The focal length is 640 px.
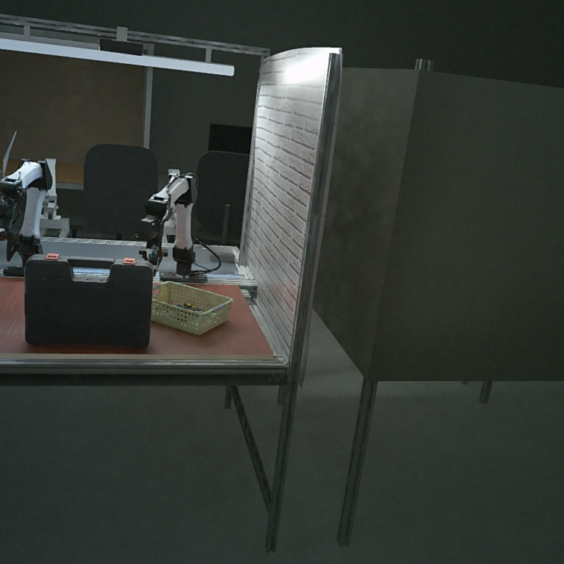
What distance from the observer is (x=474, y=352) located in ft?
7.23

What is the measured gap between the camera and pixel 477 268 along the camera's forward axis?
2099 mm

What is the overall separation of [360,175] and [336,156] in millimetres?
296

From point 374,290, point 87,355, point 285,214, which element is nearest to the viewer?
point 87,355

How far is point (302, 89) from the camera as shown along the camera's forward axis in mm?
2124

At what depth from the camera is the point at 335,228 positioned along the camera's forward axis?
8.258 feet

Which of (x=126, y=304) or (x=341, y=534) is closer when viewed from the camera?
(x=126, y=304)

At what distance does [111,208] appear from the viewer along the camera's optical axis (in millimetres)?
4046

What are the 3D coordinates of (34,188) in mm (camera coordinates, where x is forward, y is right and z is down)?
(2503, -969, -367)

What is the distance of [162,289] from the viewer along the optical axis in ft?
7.84

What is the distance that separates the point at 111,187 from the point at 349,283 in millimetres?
2217

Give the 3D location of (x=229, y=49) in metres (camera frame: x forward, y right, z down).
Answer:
(2.683, -0.221, -0.977)

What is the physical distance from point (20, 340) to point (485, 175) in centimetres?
153.8

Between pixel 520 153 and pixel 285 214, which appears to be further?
pixel 285 214

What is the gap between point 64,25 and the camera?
2.52 metres

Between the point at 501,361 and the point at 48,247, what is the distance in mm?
2025

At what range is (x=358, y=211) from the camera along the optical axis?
228.7 cm
